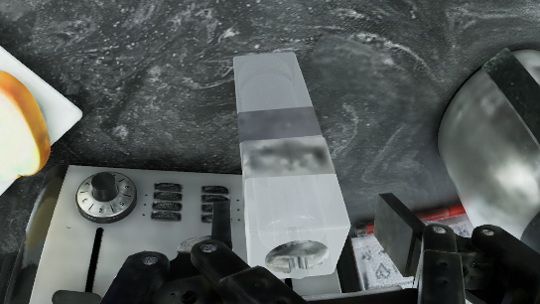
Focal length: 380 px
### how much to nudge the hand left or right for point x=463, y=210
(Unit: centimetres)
right by 25.0 centimetres

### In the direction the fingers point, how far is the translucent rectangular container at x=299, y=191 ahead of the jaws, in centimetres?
~0.6 centimetres

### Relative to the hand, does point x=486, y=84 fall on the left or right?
right

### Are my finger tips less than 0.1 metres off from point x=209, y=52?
no

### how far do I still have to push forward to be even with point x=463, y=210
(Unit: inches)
~8.0 inches

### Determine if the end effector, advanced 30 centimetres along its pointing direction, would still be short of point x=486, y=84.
no

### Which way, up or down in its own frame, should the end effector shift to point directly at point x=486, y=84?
up

